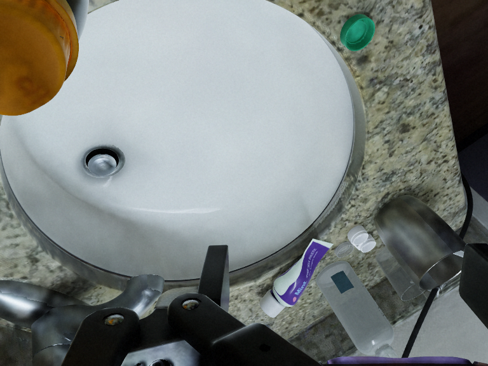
Prompt: As viewed from the wrist camera, by how much is the point at <108, 272> above or below the gripper's line?
Response: Down by 17.4 centimetres

Prompt: As viewed from the wrist camera, by how much is the point at <422, 98> above or below the gripper's line?
Response: Up by 3.0 centimetres

Prompt: As viewed from the wrist camera, by how much is the point at <110, 271> above or below the gripper's line?
Response: Down by 17.6 centimetres

Prompt: Is the point at <110, 271> beyond where the jaws end up after a 10 centimetres advance along their pointing direction? Answer yes or no.
Response: Yes

Prompt: Sideways, where's the metal cup at <428, 250> compared to the fingertips?
Response: Right by 18.1 centimetres

Prompt: Along the approach axis only, how far from the fingertips to the small white container at <357, 236>?
Response: ~39.4 centimetres

Prompt: Quick one: lateral offset from the jaws to the small white container at <357, 236>?
Response: Right by 11.0 centimetres

Prompt: How much left-right adjustment before the fingers are lined up with the point at <108, 272>?
Response: Left by 20.8 centimetres

